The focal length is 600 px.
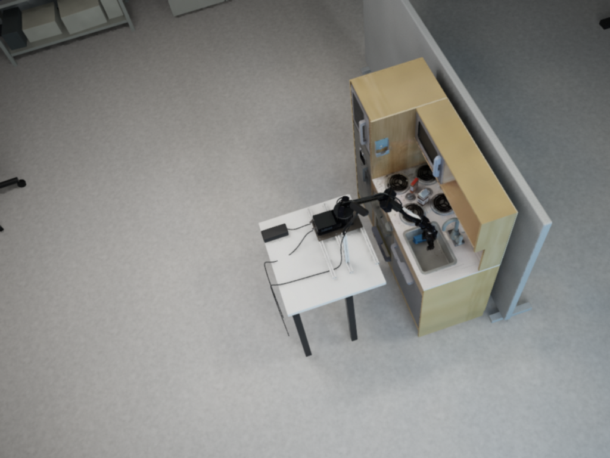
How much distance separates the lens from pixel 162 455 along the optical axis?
10.332ft

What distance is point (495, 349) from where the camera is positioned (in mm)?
3239

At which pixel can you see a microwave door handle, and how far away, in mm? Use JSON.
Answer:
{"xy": [438, 164], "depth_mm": 2720}

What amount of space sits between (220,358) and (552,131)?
2.580 meters

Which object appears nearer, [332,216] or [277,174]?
[332,216]

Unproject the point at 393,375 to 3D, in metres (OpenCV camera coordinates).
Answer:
(0.476, 0.787, 3.229)

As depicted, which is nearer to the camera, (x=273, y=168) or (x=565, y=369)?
(x=565, y=369)

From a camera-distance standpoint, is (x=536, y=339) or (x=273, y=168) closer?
(x=536, y=339)

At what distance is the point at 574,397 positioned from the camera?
3.062 m

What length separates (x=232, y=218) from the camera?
3884 mm

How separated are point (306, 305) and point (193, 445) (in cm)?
104.7

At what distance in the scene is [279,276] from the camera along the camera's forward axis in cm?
289.2

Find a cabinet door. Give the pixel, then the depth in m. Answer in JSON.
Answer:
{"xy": [412, 291], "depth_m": 3.082}

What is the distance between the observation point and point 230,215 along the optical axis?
12.791 ft

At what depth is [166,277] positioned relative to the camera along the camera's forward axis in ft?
12.181

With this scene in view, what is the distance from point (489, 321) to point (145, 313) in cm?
200.3

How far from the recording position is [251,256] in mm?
3720

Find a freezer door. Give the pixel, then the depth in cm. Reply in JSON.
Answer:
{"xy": [364, 132], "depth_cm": 298.6}

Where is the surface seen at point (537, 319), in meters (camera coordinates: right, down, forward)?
(1.275, 0.499, 3.297)

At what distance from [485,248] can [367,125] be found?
797 mm
